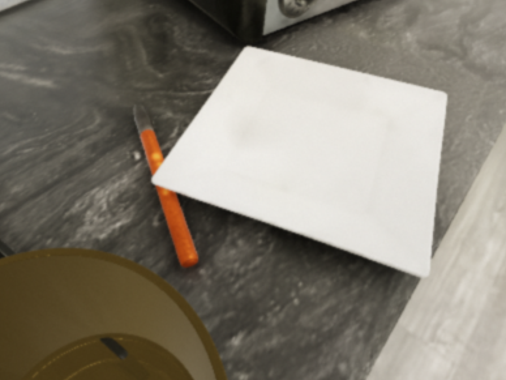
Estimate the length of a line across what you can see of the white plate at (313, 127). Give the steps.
True size ≈ 18.1 cm
Edges: (203, 105), (436, 186)
Apparent size = √((436 − 203)² + (186 − 105)²) = 247 px
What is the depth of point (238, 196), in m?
0.238
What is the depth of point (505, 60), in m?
0.360
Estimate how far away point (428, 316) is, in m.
1.067
